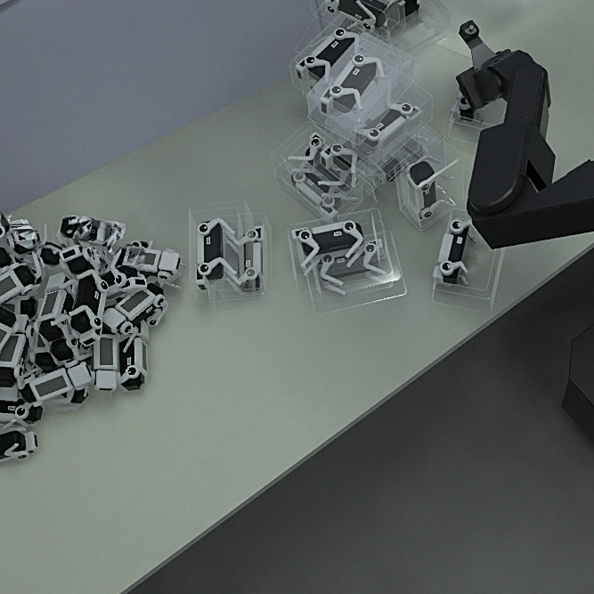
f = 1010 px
Query: Is the robot dog tray seen at [404, 44] or the spot at [549, 422] the nearer one?
Result: The robot dog tray seen at [404, 44]
Query: Could you check which is nearer to the camera, the spot at [443, 397] or the spot at [145, 366]?
Result: The spot at [145, 366]
Query: With the spot at [107, 284] as zero, what's the depth of the spot at [588, 319]? I need it in feet.
Result: Roughly 2.4 feet
Query: Could you estimate how far the spot at [347, 566] is from the camera? I need it in feet.
Result: Roughly 7.6 feet
Query: How far does the camera sit from the spot at [252, 581]? I need it in feet.
Result: Roughly 7.7 feet
